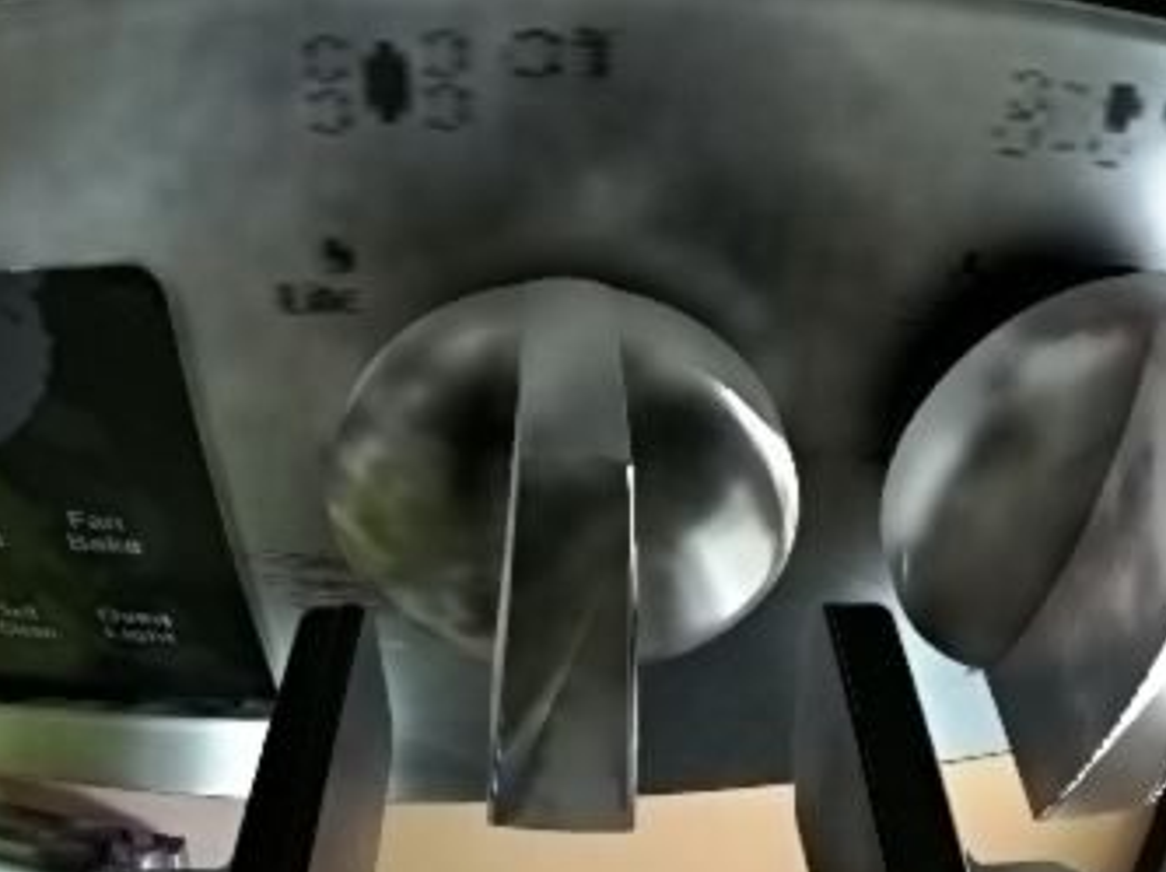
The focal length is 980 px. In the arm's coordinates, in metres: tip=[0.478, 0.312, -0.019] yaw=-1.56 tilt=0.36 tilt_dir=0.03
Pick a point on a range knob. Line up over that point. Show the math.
Range knob: pixel (642, 537)
Where the gripper would land: (599, 586)
Offset right in the image ≈ 0.004 m
Offset up in the image ≈ 0.007 m
Image right, in the arm's axes = (cos(yaw), sin(yaw)) = (cos(-1.56), sin(-1.56)) = (0.011, -1.000)
Image up, in the arm's axes = (-sin(yaw), cos(yaw)) = (1.000, 0.011)
Move = offset right × image right + offset up × image up = 0.004 × (0.011, -1.000) + 0.007 × (1.000, 0.011) = (0.007, -0.004) m
New position = tip + move = (0.478, 0.312) + (0.007, -0.004) = (0.485, 0.308) m
Distance to move = √(0.007² + (-0.004)²) = 0.008 m
Lined up before the move (within 0.02 m)? 0.008 < 0.02, so yes
